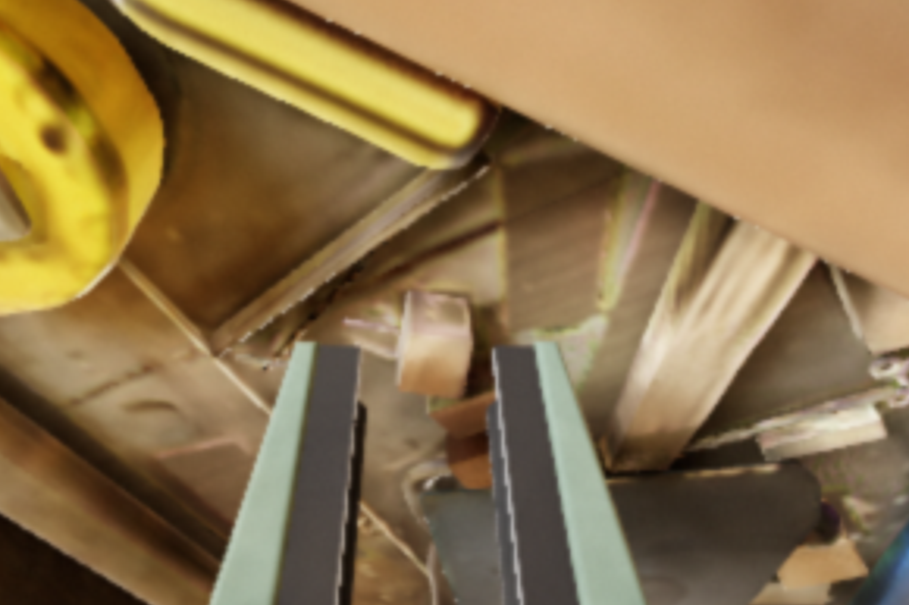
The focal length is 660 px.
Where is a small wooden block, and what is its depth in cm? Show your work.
Pixel: (440, 349)
Edges: (427, 394), (443, 295)
Span in the image = sqrt((443 - 427)^2 + (394 - 295)^2) = 100 px
True span ≈ 2.2 cm
Distance from the camera = focal length * true span / span in the image = 660 * 2.2 / 100 = 14.5 cm
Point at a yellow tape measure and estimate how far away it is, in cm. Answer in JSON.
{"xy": [14, 170], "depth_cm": 9.4}
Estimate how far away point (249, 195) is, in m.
0.125
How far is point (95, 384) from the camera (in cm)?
16.2
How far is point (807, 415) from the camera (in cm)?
16.3
